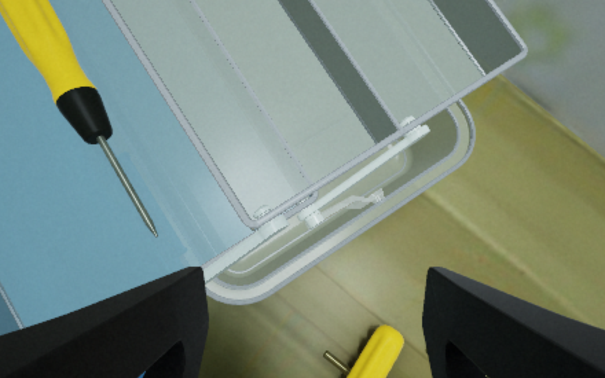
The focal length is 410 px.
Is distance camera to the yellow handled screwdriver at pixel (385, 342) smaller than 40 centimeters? yes
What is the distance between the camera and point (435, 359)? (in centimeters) 7 centimeters
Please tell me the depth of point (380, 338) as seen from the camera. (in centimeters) 23 centimeters
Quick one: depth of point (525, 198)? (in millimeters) 279 millimeters
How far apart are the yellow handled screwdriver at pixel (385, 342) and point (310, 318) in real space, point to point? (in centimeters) 5 centimeters
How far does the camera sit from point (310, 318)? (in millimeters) 242 millimeters
